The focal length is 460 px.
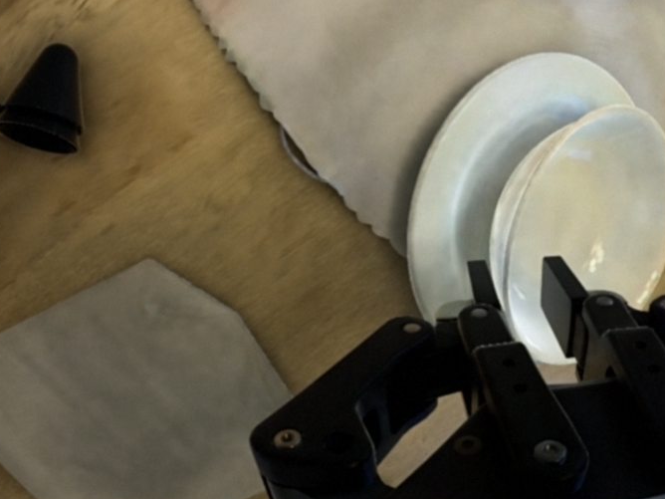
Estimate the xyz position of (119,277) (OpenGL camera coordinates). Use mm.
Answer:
(-92, -14, -188)

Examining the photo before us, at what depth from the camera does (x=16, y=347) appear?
181mm

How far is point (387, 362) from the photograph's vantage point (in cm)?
10.5

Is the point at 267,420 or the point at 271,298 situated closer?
the point at 267,420

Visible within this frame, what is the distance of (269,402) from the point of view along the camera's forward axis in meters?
0.23

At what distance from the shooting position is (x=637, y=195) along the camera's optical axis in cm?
23.0

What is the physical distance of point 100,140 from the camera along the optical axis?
0.556 feet

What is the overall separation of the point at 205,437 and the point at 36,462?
0.324 ft

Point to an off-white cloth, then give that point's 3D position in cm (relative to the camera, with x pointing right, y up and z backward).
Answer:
[410,1], at (3.2, 10.9, -18.2)

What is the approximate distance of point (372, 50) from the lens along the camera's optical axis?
186mm

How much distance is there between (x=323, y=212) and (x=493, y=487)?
152 mm

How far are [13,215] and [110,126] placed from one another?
5.9 cm

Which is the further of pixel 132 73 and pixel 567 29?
pixel 567 29

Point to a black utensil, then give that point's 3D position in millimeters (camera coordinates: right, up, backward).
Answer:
[59, 140], at (-111, 37, -161)

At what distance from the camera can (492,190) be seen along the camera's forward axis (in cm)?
22.2

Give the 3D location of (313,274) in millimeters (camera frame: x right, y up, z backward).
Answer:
(-9, -11, -214)

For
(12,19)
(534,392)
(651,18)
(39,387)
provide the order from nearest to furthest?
(534,392) → (12,19) → (39,387) → (651,18)

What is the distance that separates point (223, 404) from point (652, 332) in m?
0.19

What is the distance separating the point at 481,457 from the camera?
0.07 metres
